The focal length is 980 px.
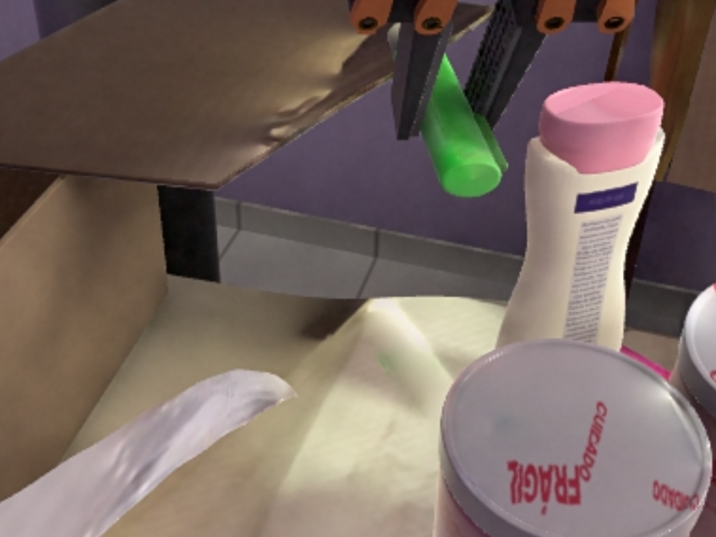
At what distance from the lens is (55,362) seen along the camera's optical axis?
469mm

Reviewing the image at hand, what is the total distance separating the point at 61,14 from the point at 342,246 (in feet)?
4.840

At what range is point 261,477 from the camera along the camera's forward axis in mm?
492

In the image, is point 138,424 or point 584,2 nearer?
point 584,2

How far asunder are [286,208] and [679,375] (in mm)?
1870

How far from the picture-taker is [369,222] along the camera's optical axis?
220.8 centimetres

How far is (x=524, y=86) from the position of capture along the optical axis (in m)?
1.891

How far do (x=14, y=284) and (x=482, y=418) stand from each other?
20.4cm

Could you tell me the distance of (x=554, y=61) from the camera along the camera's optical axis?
1.842 m

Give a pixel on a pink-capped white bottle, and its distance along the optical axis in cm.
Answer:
(586,123), 40.4 cm

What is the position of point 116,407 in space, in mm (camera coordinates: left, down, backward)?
(128, 73, -525)

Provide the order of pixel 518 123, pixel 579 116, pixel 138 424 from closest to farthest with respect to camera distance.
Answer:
pixel 138 424, pixel 579 116, pixel 518 123

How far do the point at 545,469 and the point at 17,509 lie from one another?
0.589ft

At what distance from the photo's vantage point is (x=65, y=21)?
81.1cm

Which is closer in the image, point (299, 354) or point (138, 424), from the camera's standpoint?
point (138, 424)

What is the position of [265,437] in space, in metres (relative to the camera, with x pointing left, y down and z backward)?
(0.047, 0.086, -0.512)

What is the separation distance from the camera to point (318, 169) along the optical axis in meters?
2.159

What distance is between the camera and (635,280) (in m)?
2.088

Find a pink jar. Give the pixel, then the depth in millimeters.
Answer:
(579, 460), 363 millimeters
